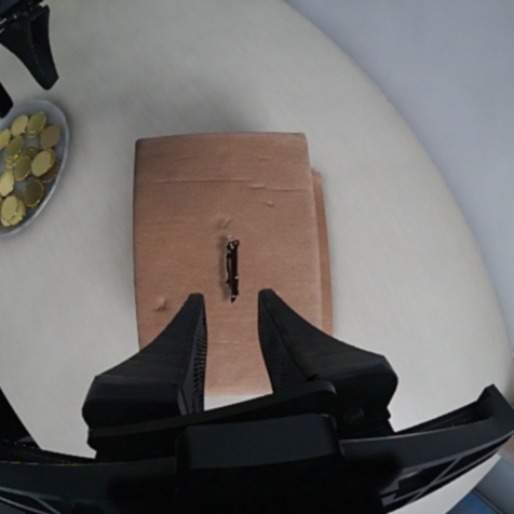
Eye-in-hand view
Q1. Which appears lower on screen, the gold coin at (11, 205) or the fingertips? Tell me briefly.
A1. The fingertips are lower in the image.

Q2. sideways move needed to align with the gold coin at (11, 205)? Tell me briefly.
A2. 10.7 in to the left, approximately.

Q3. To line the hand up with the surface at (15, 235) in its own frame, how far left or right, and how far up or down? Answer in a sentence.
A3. Move the gripper 10.7 in to the left and 0.7 in down.

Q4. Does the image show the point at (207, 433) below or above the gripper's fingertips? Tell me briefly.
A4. In the image, the point at (207, 433) is below the gripper's fingertips.

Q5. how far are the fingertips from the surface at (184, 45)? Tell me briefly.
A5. 15.0 in away.

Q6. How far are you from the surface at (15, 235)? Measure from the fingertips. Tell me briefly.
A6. Distance is 13.2 in.

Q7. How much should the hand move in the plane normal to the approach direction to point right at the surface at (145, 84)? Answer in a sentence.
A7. The gripper should go 3.8 in to the left and 6.0 in up.

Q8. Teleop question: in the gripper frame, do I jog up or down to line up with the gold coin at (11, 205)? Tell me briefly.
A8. It's up in the gripper's frame.

